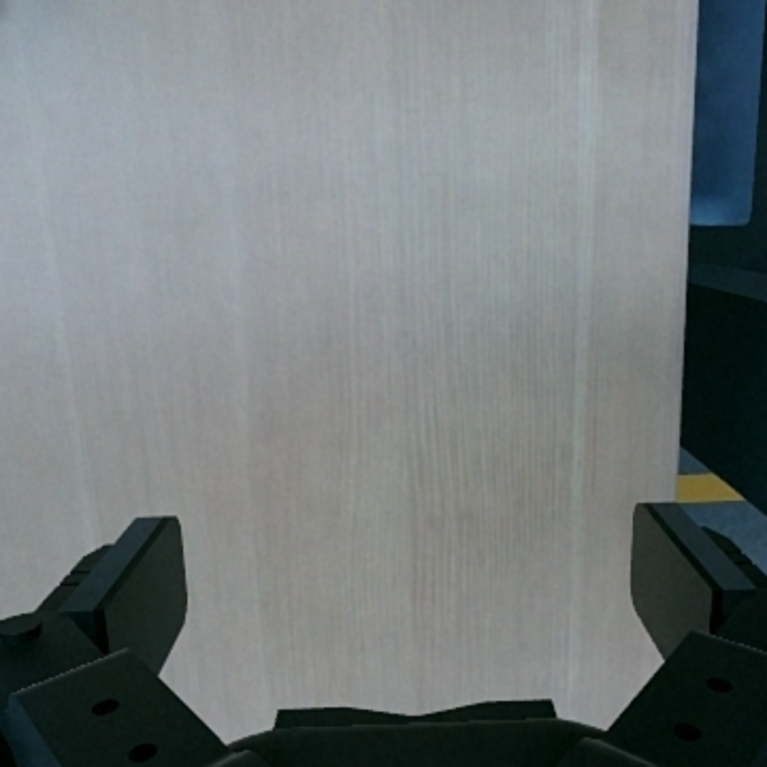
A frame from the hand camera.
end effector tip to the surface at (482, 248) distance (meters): 0.286
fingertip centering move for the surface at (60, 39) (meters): 0.168 to the left, 0.146 up
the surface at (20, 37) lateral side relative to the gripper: left
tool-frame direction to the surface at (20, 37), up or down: up
